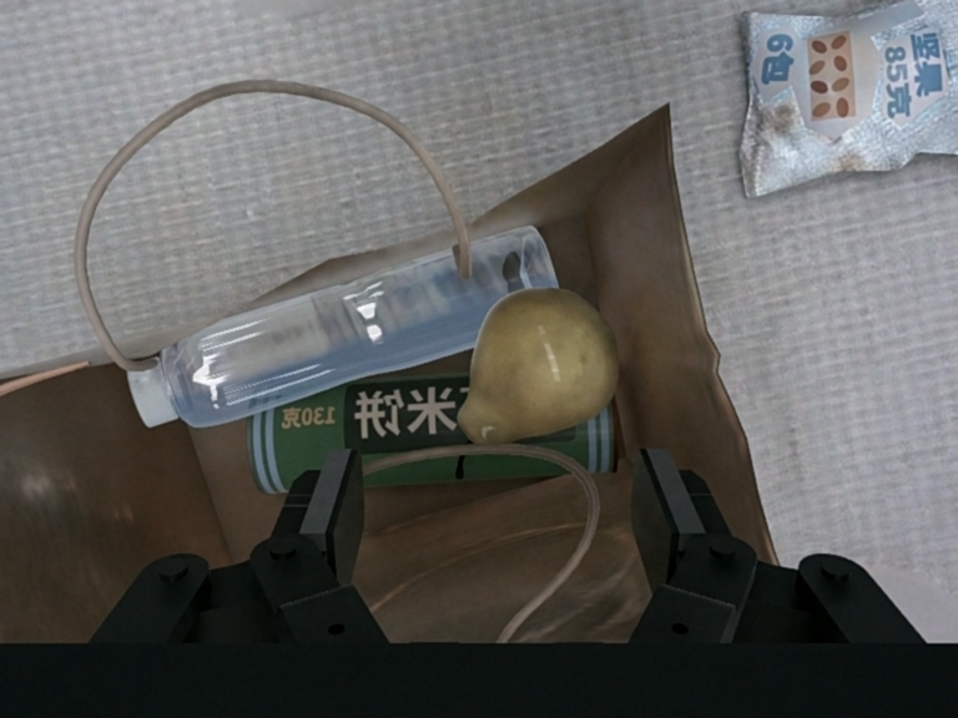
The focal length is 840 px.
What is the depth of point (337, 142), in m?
0.523
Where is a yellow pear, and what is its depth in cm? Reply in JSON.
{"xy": [541, 379], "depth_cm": 40.8}
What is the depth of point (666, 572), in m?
0.165
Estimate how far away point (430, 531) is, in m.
0.486
